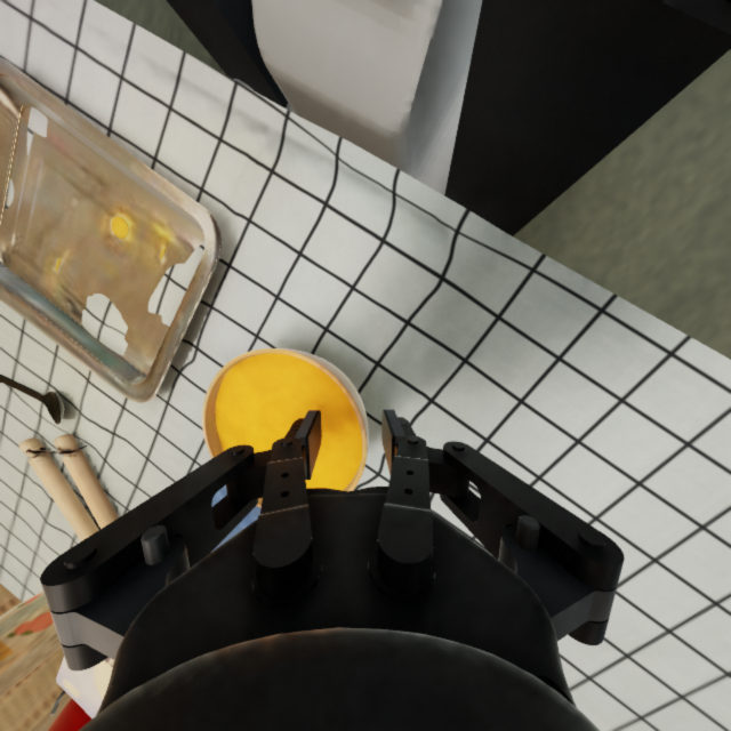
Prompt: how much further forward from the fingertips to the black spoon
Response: Roughly 0.136 m.

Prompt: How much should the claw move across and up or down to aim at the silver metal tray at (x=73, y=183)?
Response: Left 0.242 m / up 0.178 m.

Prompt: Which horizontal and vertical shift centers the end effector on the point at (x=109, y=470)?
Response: Left 0.275 m / down 0.105 m.

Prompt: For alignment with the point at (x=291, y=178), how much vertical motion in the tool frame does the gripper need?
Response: Up 0.162 m.

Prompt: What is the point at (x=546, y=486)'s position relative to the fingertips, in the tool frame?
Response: Right 0.143 m / down 0.058 m / forward 0.020 m.

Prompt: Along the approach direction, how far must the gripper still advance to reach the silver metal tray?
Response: Roughly 0.120 m.

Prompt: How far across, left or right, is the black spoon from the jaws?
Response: Left 0.325 m.

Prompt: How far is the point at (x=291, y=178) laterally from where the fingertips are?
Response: Left 0.042 m.

